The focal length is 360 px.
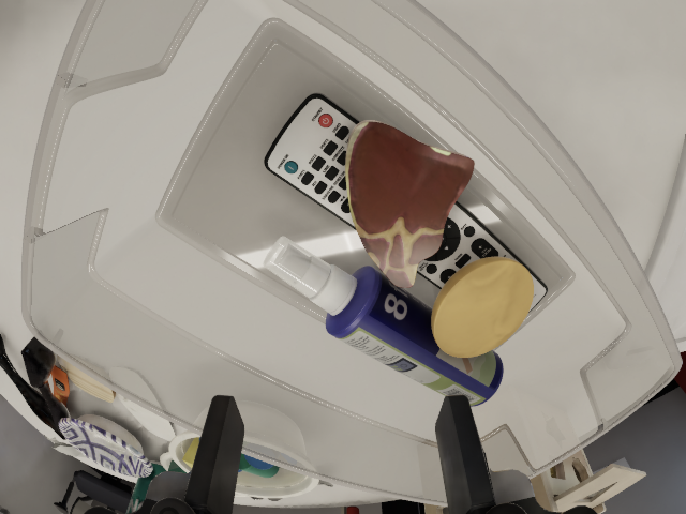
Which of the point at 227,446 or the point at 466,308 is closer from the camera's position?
the point at 227,446

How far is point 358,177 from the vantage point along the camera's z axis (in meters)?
0.171

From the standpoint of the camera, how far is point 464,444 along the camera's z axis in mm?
83

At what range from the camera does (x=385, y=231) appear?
0.184 metres

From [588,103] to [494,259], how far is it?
126 mm

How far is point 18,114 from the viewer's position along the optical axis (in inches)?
6.89

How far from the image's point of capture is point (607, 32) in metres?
0.150

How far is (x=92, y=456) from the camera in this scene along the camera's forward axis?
0.386 m

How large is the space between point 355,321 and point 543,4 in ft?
0.730

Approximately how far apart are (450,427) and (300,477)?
30.9 cm

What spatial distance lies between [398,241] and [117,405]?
402 millimetres

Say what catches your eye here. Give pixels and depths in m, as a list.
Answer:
- toy steak [404,180]: 0.172 m
- toy food [490,304]: 0.201 m
- patterned paper bowl [101,444]: 0.403 m
- clear cap [282,260]: 0.198 m

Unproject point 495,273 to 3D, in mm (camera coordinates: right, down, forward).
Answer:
(87, 9, 191)

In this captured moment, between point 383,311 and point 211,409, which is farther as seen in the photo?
point 383,311

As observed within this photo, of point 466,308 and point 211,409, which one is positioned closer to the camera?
point 211,409

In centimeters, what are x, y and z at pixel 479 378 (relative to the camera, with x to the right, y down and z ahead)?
(9.8, 8.8, 23.3)

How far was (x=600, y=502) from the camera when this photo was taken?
0.239 metres

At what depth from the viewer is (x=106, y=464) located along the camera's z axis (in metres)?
0.394
